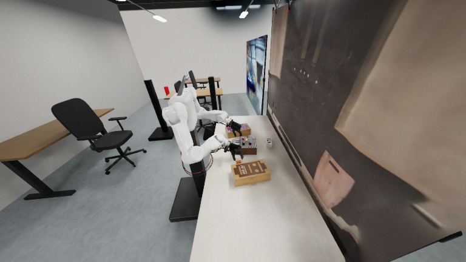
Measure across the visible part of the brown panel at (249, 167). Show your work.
True span ≈ 24.5 cm
Endpoints: (234, 171), (265, 165)
Span in pixels = sqrt((265 - 234)^2 + (171 - 165)^2) = 32 px
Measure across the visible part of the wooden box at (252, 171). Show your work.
True span ≈ 27.6 cm
Endpoints: (232, 176), (268, 168)
Span in pixels = sqrt((268 - 232)^2 + (176 - 168)^2) = 37 px
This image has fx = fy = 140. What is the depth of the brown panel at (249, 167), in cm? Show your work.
Distance from the camera = focal length * true span / span in pixels = 140 * 24.5 / 32 = 107.2 cm
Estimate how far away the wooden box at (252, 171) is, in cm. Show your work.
Distance from the camera = focal length * true span / span in pixels = 140 * 27.6 / 37 = 104.4 cm
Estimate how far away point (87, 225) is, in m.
1.51
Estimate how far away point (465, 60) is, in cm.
31.2
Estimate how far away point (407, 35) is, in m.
0.41
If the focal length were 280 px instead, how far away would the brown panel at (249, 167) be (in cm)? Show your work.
Distance from the camera = focal length * true span / span in pixels = 280 * 24.5 / 32 = 214.4 cm
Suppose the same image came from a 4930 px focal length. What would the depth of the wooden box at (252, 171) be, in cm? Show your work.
Distance from the camera = focal length * true span / span in pixels = 4930 * 27.6 / 37 = 3677.5 cm
